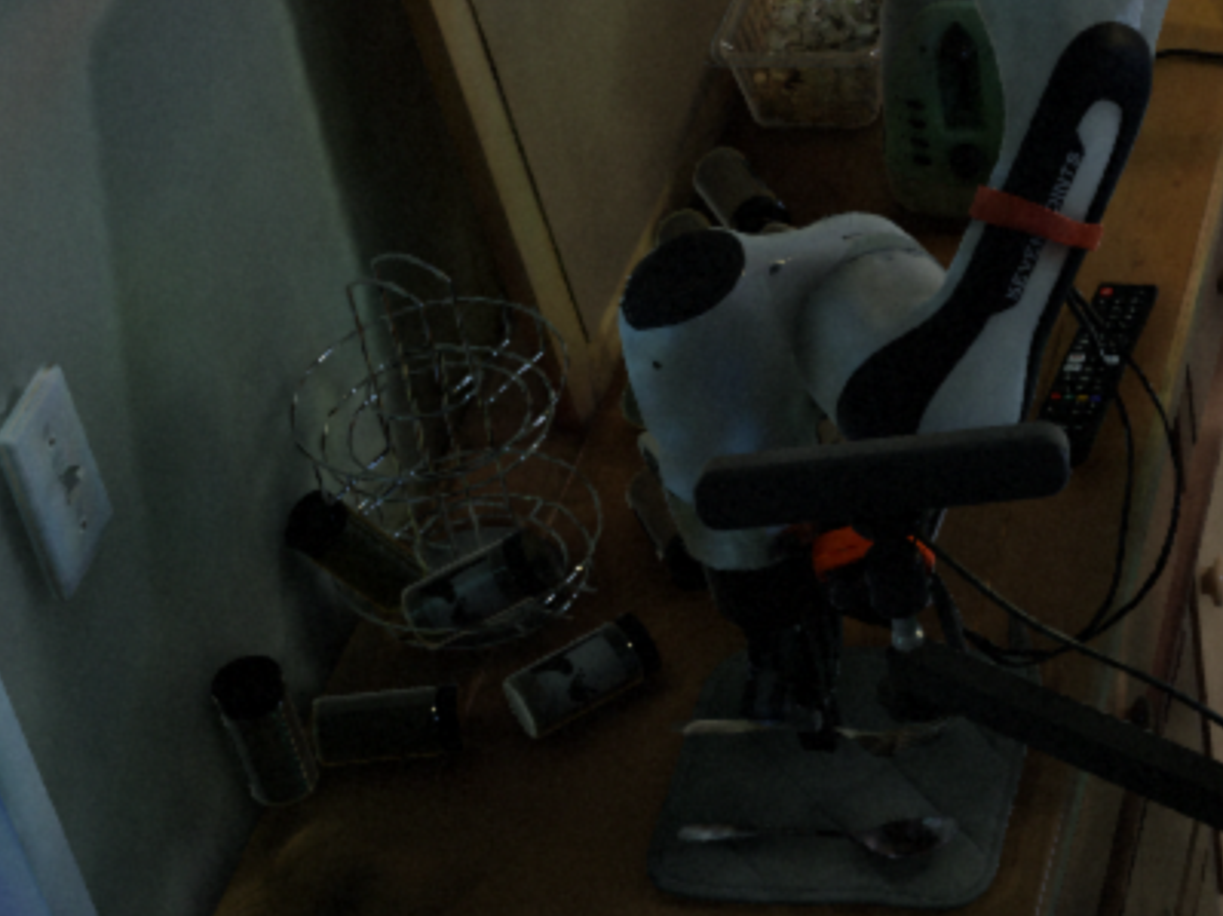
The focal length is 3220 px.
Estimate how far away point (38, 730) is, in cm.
175.2
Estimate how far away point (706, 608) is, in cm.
208.4
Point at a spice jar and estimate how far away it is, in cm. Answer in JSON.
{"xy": [485, 574], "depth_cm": 202.9}
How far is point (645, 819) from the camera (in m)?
1.95
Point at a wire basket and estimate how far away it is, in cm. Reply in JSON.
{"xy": [439, 549], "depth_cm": 215.4}
